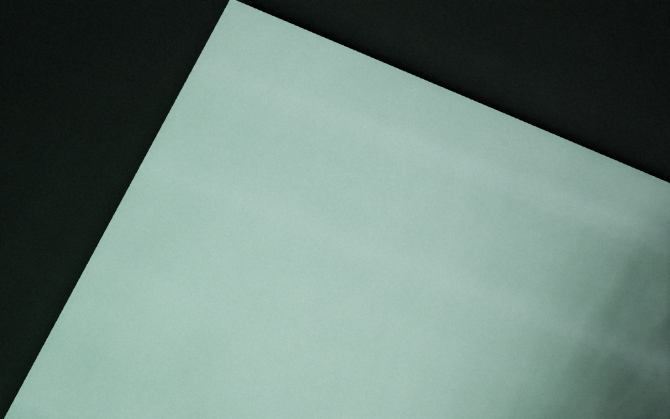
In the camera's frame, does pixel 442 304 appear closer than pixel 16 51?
Yes

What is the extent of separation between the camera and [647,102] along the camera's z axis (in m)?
0.208

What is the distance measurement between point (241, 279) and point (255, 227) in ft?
0.048

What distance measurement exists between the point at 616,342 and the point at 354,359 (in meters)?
0.069

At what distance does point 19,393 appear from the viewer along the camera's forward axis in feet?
0.600

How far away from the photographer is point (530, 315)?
187 millimetres

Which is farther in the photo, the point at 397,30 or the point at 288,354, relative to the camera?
the point at 397,30

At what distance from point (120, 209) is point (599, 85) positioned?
14.4 centimetres

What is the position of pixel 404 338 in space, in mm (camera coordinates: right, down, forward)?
(18, 34, 186)

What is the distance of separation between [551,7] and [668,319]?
0.321 ft

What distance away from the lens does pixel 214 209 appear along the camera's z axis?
0.194m

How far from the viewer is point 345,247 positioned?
0.628 ft

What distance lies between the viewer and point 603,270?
19.0 centimetres

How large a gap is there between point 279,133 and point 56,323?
3.10 inches

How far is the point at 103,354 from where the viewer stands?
0.607 ft

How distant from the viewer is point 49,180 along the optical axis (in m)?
0.203

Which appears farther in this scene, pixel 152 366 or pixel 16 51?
pixel 16 51

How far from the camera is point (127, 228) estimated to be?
0.632ft

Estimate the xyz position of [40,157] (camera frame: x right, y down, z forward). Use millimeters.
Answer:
(-86, -15, 204)

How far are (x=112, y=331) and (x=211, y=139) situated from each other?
59 mm

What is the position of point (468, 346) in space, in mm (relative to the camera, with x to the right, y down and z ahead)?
(35, 36, 185)
